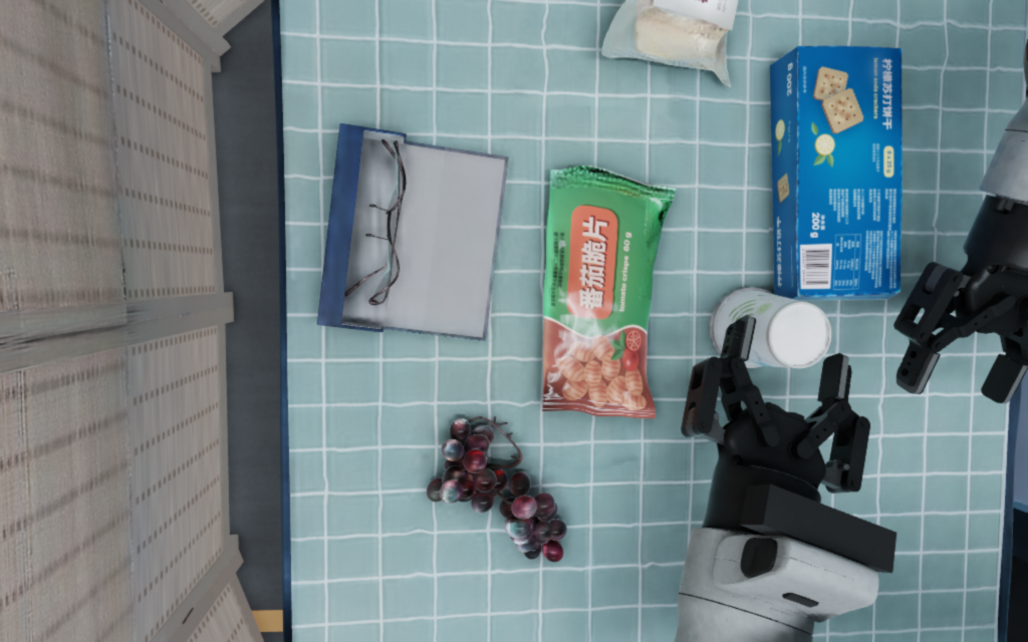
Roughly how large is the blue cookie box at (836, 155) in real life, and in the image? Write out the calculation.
Real size ≈ 21.0 cm
Endpoints: (836, 46), (836, 299)
Size in the image = 299 − 46 = 253 px
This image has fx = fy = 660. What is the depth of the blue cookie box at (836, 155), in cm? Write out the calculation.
Depth = focal length × real size ÷ size in the image = 660 × 21.0 ÷ 253 = 54.8 cm
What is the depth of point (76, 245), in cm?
74.9
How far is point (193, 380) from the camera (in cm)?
107.5
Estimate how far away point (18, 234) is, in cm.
65.1
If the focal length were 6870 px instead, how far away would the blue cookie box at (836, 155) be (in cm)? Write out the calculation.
Depth = focal length × real size ÷ size in the image = 6870 × 21.0 ÷ 253 = 570.2 cm
